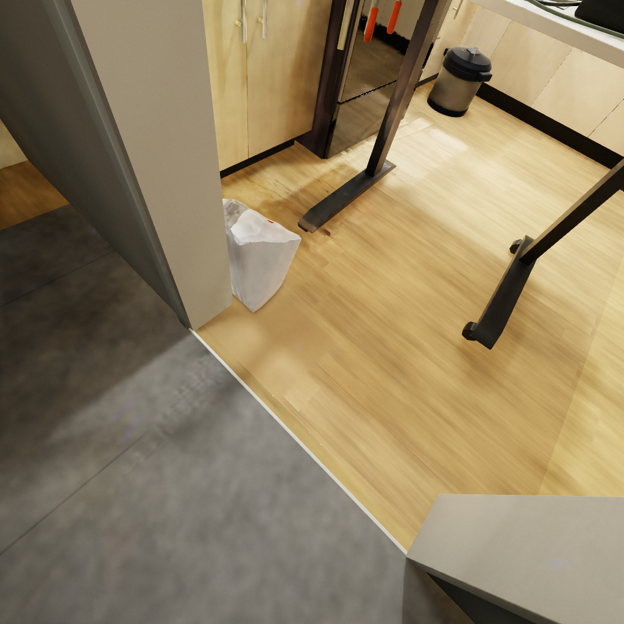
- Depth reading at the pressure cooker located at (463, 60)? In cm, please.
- 179.9 cm or so.
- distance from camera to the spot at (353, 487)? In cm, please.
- About 81.9 cm.
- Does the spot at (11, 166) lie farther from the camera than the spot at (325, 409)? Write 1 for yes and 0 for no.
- 1
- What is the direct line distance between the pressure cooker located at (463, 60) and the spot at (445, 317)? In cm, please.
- Just about 170.0 cm.
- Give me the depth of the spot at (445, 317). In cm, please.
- The camera is 116.3 cm from the spot at (445, 317).
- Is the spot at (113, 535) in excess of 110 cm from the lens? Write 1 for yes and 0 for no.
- 0
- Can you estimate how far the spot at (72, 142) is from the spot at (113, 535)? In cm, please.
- roughly 86.1 cm
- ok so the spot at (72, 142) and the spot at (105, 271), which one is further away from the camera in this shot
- Farther: the spot at (105, 271)
